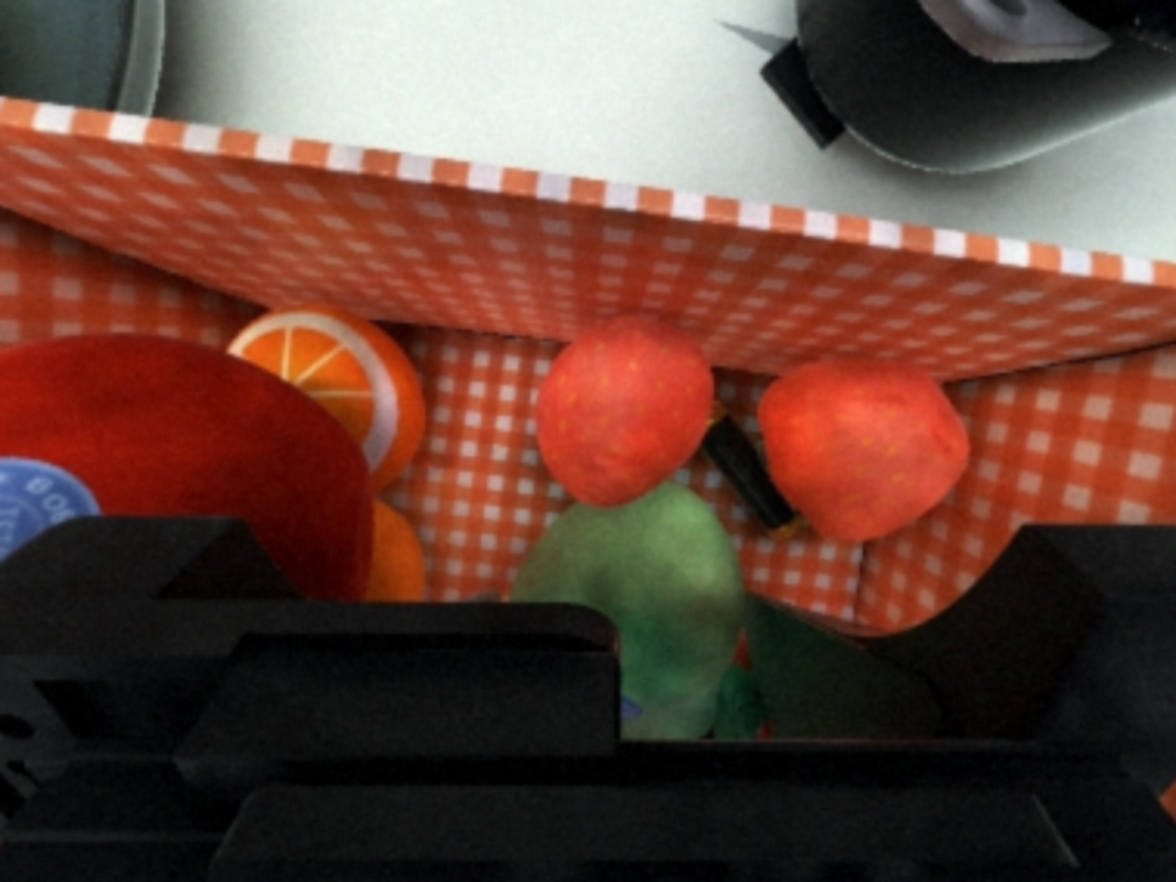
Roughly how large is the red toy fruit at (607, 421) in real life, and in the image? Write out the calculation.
Actual size ≈ 5.4 cm
Endpoints: (552, 477), (691, 338)
Size in the image = sqrt((691 - 552)^2 + (477 - 338)^2) = 197 px
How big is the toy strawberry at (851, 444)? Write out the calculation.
Actual size ≈ 4.9 cm
Endpoints: (779, 493), (936, 388)
Size in the image = sqrt((936 - 779)^2 + (493 - 388)^2) = 189 px
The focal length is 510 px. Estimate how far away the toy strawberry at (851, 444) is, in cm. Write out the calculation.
Distance = focal length * actual size / size in the image = 510 * 4.9 / 189 = 13.2 cm
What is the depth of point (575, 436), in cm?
12.8
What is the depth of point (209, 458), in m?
0.08
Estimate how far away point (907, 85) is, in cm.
13.1
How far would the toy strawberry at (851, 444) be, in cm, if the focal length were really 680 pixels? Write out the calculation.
Distance = focal length * actual size / size in the image = 680 * 4.9 / 189 = 17.6 cm
